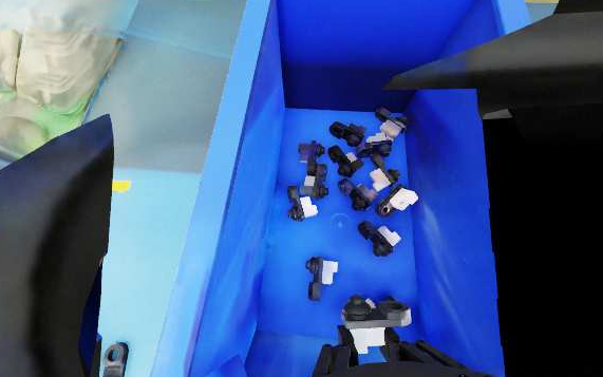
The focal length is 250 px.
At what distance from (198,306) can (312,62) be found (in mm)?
264

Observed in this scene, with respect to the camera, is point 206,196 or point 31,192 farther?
point 206,196

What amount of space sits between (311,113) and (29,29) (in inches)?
20.67

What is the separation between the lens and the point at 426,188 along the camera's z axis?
270mm

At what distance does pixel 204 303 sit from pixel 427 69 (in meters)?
0.134

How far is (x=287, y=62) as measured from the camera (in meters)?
0.284

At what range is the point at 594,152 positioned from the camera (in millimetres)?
13

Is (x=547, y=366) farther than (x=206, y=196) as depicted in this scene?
No

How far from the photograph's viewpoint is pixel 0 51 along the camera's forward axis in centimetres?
40.3

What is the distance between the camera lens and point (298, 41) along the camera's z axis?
257mm

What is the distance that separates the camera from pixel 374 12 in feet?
0.729

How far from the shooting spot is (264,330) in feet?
0.890

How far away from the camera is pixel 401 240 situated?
29.8 centimetres

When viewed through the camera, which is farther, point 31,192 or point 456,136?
point 456,136

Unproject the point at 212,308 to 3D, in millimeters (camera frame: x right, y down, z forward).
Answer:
(-50, 68, 144)

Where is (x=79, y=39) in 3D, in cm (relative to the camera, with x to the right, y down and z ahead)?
(-37.6, -25.3, 40.9)

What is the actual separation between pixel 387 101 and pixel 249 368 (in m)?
0.336
